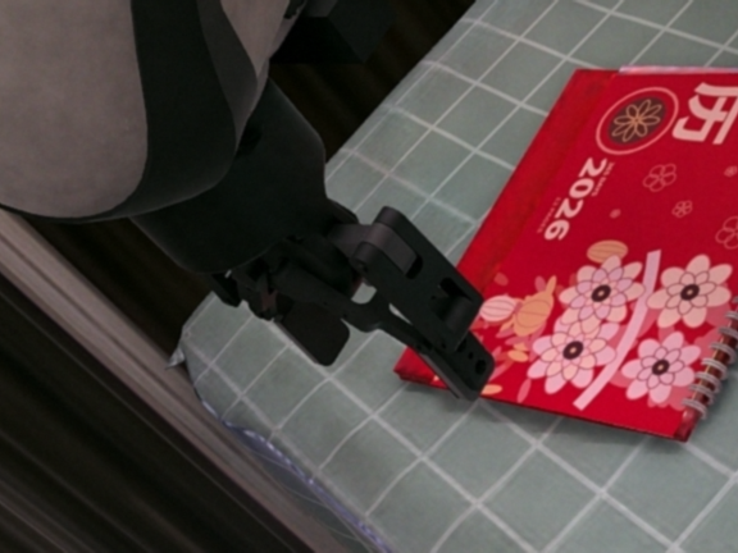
**Question:** I'd like the distance from the camera to the red spiral calendar at (587, 234).
A: 708 mm
B: 396 mm
**Answer:** A: 708 mm

**Question:** What's the depth of pixel (123, 163) in this frame?
A: 716 mm
B: 340 mm
**Answer:** B: 340 mm

**Question:** The red spiral calendar at (587, 234) is how far from pixel (504, 167)?
A: 158 mm
B: 107 mm
**Answer:** B: 107 mm

**Question:** Say the depth of pixel (546, 324).
A: 685 mm
B: 1136 mm
**Answer:** A: 685 mm

